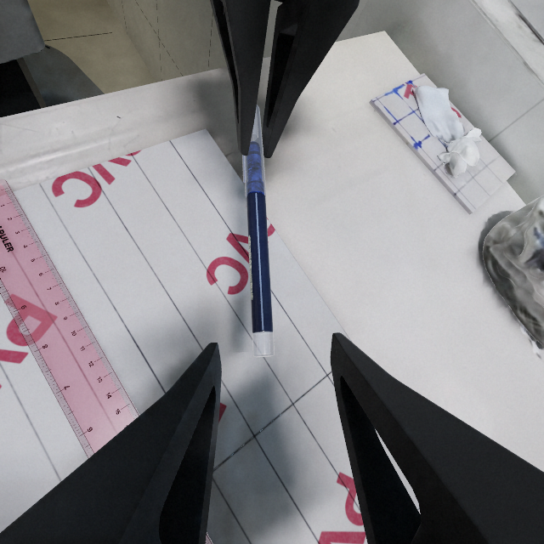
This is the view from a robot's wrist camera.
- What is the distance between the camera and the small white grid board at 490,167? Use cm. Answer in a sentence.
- The depth is 33.1 centimeters.
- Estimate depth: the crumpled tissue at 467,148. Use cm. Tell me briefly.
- Approximately 30.3 centimeters.
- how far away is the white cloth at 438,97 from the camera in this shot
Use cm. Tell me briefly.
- Roughly 32.8 centimeters.
